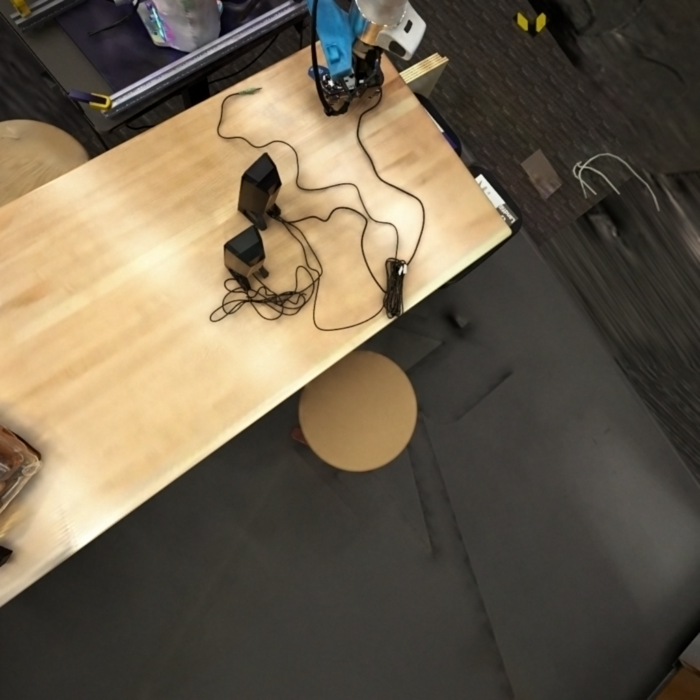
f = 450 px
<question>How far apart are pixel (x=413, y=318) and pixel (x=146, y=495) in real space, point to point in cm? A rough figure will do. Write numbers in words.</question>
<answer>One hundred forty centimetres</answer>
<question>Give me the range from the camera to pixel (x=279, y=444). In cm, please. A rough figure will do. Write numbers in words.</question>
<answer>One hundred eighty-two centimetres</answer>
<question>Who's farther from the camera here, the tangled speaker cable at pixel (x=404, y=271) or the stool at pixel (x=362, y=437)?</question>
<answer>The stool</answer>
